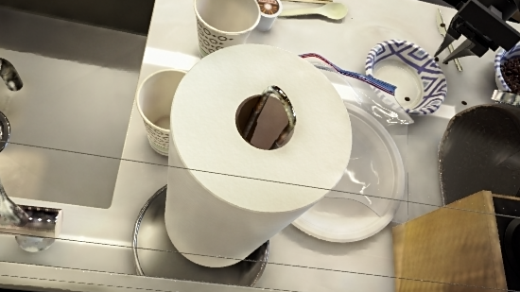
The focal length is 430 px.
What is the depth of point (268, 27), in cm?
74.7
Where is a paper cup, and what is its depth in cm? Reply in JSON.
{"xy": [214, 6], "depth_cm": 65.6}
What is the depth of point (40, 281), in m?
0.438
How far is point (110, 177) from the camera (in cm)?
76.5
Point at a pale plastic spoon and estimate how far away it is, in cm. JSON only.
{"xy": [339, 12], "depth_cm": 80.0}
